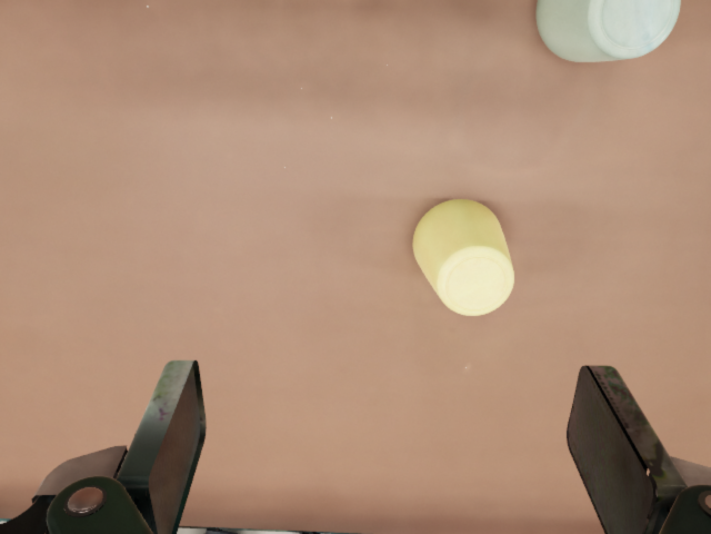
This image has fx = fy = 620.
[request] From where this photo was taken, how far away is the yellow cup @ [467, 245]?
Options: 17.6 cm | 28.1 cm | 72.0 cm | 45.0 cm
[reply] 45.0 cm
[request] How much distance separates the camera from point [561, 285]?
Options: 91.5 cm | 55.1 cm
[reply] 55.1 cm
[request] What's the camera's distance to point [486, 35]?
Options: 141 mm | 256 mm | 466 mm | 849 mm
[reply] 466 mm
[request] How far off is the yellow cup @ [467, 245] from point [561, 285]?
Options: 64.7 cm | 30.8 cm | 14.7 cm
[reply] 14.7 cm
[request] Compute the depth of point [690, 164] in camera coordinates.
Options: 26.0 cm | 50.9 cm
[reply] 50.9 cm
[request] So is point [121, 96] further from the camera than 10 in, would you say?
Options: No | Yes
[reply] Yes
